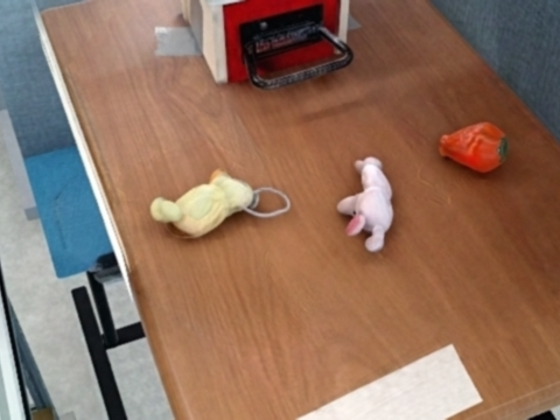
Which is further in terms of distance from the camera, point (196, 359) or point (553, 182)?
point (553, 182)

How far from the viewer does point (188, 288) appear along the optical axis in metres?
0.635

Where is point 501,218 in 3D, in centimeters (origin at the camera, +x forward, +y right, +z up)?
(68.1, 18.3, -0.7)

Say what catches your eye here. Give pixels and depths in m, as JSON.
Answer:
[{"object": "wooden drawer box", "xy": [205, 40], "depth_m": 0.794}, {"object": "pale yellow plush toy", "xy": [200, 207], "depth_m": 0.654}, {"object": "pale pink plush toy", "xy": [377, 221], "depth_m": 0.656}]

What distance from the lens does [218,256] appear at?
0.656m

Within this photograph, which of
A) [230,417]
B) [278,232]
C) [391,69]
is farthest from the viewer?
[391,69]

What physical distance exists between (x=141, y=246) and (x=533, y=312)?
0.307 m

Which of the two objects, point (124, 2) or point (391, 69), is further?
point (124, 2)

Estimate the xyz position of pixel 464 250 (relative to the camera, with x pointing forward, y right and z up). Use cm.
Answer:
(65.9, 14.8, -3.2)

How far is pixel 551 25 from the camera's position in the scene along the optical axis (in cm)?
72.4

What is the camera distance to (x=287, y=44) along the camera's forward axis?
77.5cm

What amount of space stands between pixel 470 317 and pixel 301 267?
134 mm

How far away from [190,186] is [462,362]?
270 mm

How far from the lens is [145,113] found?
768 millimetres

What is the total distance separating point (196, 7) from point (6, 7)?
23.3 cm

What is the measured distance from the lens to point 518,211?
2.252ft

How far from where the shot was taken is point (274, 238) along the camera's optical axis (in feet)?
2.190

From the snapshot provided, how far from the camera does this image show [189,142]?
0.742 m
